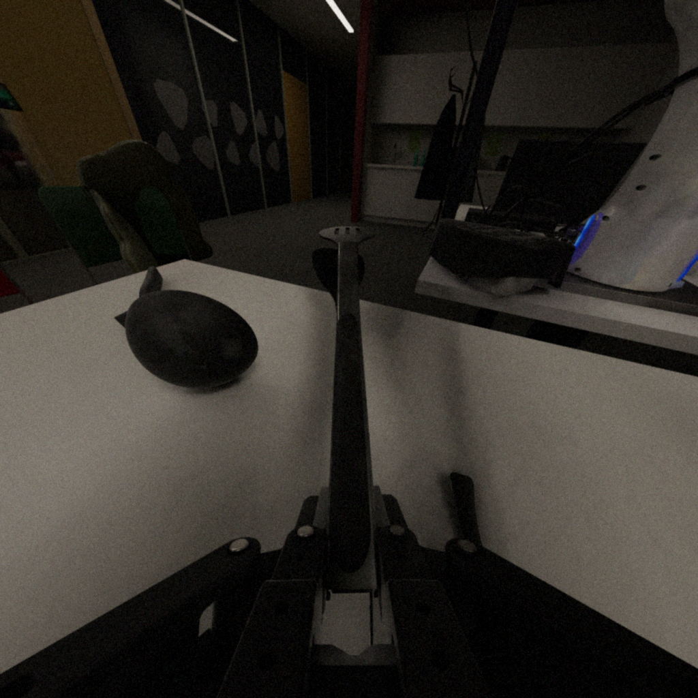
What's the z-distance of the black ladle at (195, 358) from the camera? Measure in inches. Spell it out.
seven inches
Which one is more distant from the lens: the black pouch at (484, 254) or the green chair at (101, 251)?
the green chair
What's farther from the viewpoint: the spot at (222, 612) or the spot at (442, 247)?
the spot at (442, 247)
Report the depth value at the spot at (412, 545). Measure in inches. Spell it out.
three inches
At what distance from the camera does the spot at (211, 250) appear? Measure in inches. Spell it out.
fifty-one inches
